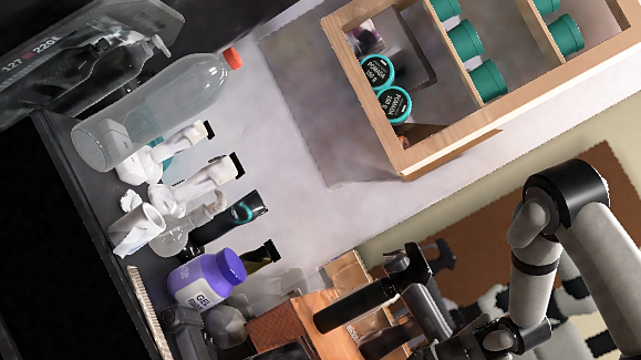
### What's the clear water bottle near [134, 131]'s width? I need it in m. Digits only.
0.083

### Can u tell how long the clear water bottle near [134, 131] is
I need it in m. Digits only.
0.287

